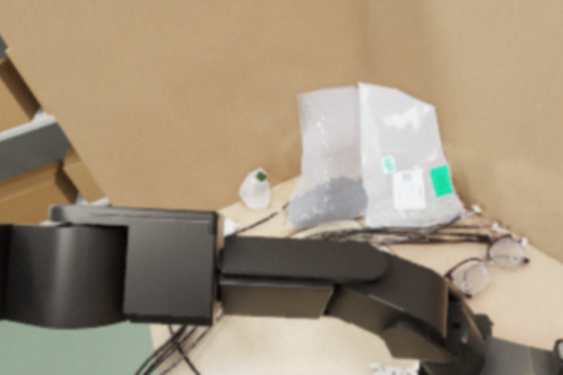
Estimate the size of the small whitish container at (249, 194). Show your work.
Actual span ≈ 8.4 cm
Edge pixels: (251, 173), (258, 209)
Apparent span = √((258 − 251)² + (209 − 173)²) = 37 px
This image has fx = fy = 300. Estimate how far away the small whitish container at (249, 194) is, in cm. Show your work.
Depth = focal length × actual span / apparent span = 300 × 8.4 / 37 = 68.1 cm
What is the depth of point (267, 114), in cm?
63.4
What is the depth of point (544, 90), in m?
0.388
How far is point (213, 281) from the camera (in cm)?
26.1
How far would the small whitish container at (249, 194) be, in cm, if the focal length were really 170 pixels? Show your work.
Depth = focal length × actual span / apparent span = 170 × 8.4 / 37 = 38.6 cm
